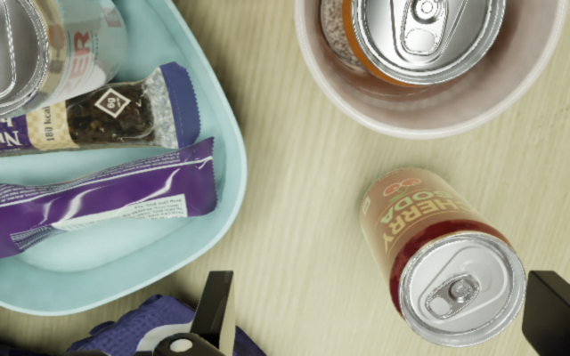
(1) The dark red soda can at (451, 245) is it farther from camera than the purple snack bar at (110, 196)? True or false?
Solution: False.
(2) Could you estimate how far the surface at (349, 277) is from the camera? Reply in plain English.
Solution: About 334 millimeters from the camera.
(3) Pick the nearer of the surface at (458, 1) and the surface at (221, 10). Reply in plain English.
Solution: Closer: the surface at (458, 1)
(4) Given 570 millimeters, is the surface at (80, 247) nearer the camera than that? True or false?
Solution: True.
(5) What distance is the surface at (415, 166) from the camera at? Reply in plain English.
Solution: Approximately 315 millimeters.
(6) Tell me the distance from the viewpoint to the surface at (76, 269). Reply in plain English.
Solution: Its depth is about 325 millimeters.
